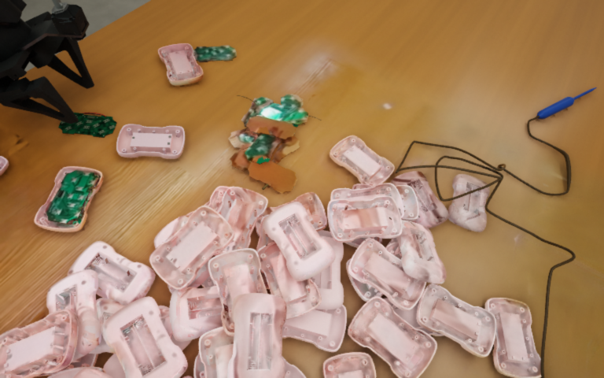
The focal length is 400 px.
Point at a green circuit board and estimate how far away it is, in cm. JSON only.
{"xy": [85, 124], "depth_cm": 56.6}
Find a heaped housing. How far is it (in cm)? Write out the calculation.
Position in the image: (258, 346)
Edge pixels: (234, 335), (282, 336)
Span in the image = √((282 − 234)² + (336 − 335)²) = 48 px
Real span ≈ 4.5 cm
Distance from the camera = focal length × real span / span in the image = 400 × 4.5 / 48 = 37.5 cm
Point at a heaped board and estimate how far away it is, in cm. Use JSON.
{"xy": [244, 139], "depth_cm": 58.1}
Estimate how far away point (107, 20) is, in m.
1.85
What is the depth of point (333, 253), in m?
0.43
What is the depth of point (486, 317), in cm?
45.5
